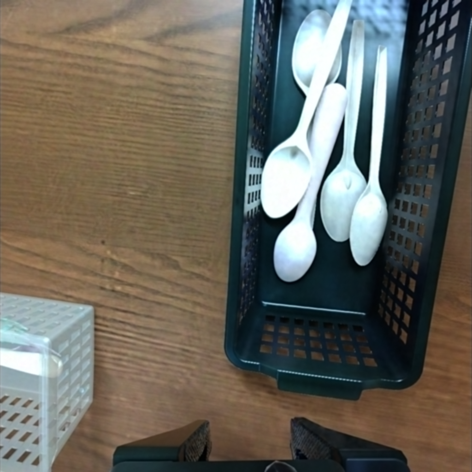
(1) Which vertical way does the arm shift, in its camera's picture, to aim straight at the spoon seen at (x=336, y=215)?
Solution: Up
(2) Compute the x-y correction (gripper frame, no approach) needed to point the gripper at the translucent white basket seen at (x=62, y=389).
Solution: Left by 0.185 metres, down by 0.059 metres
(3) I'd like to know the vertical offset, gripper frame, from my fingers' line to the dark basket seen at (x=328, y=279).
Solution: Up by 0.061 metres
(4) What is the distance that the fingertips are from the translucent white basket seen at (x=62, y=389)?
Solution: 0.268 metres
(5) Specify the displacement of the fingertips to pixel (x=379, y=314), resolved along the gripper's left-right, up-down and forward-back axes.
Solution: Right by 0.107 metres, up by 0.035 metres, forward by 0.106 metres
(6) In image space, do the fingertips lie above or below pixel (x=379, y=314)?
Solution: Below
